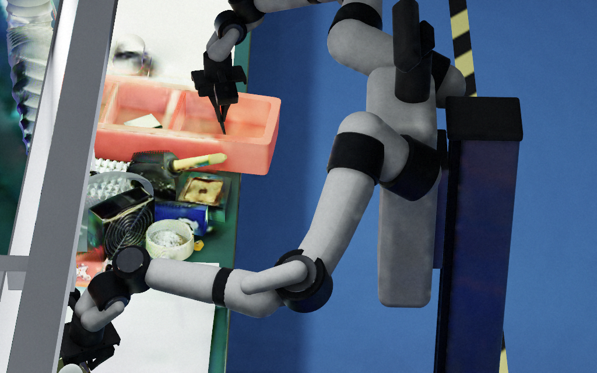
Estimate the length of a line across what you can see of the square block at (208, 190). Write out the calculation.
Physical size ≈ 6.3 cm
Opposite edges: (188, 187), (220, 193)
Size in the image = sqrt((220 - 188)^2 + (193 - 187)^2) = 33 px
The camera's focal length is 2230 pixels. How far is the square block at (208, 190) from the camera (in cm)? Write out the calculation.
Distance from the camera = focal length * physical size / size in the image = 2230 * 6.3 / 33 = 425.7 cm
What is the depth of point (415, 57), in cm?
361.7
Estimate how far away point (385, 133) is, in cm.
360.3
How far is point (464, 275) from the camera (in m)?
3.939
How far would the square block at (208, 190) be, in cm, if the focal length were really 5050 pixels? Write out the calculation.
Distance from the camera = focal length * physical size / size in the image = 5050 * 6.3 / 33 = 964.1 cm
